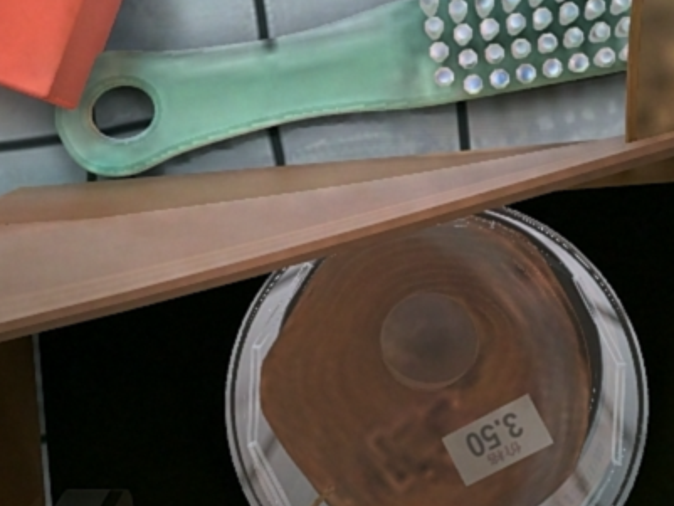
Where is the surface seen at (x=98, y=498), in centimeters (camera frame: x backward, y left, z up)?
(-14.4, 2.6, -2.7)

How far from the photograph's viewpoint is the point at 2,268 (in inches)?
4.24

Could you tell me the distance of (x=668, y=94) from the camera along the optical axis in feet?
0.25

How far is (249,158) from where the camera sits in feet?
1.09

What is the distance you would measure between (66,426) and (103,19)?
0.343 feet

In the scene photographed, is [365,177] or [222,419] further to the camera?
[222,419]

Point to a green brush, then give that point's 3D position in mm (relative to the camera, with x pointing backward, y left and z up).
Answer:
(474, 47), at (-320, -34, 51)

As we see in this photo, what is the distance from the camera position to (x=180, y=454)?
1.101ft

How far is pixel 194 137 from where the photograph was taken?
32.7 centimetres

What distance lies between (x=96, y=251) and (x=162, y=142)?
0.23m

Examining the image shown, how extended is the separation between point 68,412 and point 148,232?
0.759 ft

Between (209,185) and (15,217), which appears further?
(209,185)

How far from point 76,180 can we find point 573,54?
0.13 m

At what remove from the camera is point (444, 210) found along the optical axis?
0.214 ft

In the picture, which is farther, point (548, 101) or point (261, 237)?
point (548, 101)

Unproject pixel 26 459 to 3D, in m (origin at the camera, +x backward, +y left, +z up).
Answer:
(-0.281, 0.067, -0.044)

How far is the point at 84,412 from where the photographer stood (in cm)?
33.7

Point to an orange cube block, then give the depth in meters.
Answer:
(52, 4), 0.300 meters

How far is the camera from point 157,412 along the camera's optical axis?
336 millimetres
